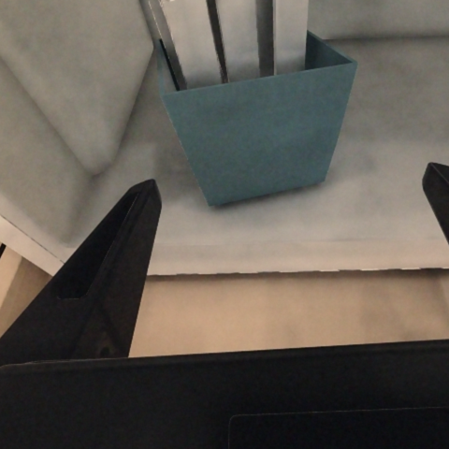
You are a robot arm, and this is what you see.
Prompt: Test item: indicate whether the point at 85,70 is located left or right of the gripper.
Response: left

Prompt: Left of the end effector or right of it, where's the point at 202,174?
Response: left

Prompt: Looking at the image, how far left or right of the fingertips is the point at 357,93? A rough figure will do.
Response: 3 in right

Prompt: From the fingertips, how far forward (along the gripper axis) is the point at 85,70? A rough figure will do.
Response: 4 in

Prompt: If the hand keeps moving straight where it points, how far until the fingertips are level with the point at 357,93? A rough figure will do.
Response: 6 in

